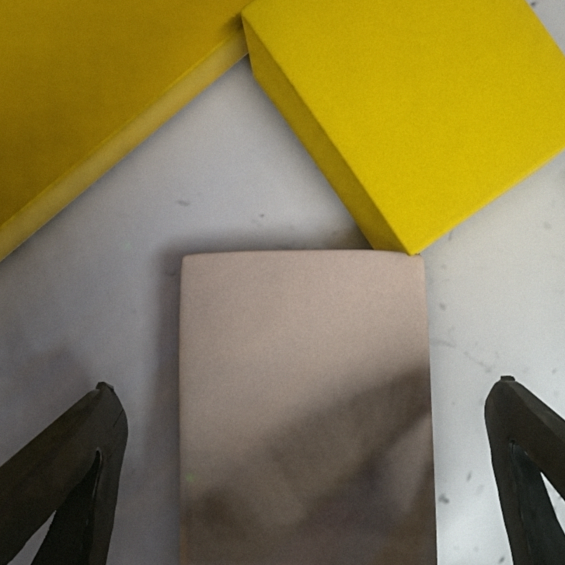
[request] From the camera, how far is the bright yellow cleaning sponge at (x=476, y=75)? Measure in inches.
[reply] About 4.6 inches.
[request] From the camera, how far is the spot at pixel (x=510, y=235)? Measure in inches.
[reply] About 5.5 inches.
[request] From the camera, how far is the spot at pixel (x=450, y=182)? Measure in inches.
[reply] About 4.5 inches.
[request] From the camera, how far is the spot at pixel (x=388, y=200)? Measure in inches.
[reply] About 4.5 inches.
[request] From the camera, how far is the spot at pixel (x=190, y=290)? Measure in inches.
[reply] About 4.6 inches.
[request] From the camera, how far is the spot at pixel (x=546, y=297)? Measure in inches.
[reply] About 5.4 inches.
